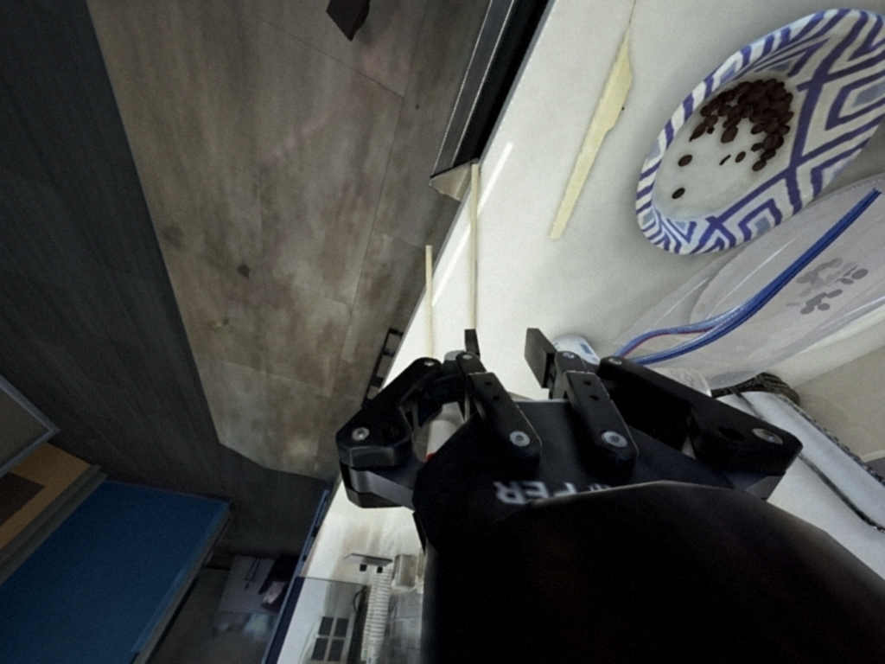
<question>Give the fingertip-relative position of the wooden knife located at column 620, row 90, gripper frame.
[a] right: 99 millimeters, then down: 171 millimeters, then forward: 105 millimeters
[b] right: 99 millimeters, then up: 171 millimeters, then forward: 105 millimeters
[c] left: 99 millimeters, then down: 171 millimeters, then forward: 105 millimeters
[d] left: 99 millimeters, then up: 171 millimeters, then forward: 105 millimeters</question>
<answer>[b]</answer>
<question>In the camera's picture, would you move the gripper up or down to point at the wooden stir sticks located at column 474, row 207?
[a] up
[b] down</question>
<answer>[a]</answer>
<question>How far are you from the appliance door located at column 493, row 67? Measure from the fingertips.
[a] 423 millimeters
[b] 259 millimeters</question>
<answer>[b]</answer>
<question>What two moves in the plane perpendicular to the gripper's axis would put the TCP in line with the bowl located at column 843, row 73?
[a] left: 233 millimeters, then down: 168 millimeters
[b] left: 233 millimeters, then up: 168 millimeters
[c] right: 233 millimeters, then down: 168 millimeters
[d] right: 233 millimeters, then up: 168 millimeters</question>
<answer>[d]</answer>
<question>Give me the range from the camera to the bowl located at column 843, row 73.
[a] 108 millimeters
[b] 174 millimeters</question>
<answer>[b]</answer>
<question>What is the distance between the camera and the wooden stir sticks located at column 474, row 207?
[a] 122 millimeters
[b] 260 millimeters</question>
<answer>[b]</answer>
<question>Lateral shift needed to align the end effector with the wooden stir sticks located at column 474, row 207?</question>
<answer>Left: 9 millimeters.</answer>
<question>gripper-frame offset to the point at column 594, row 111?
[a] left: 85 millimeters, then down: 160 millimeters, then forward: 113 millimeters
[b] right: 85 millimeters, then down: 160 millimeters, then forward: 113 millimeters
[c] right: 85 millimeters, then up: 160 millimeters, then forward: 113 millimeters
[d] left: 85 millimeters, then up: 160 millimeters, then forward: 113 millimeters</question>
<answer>[c]</answer>
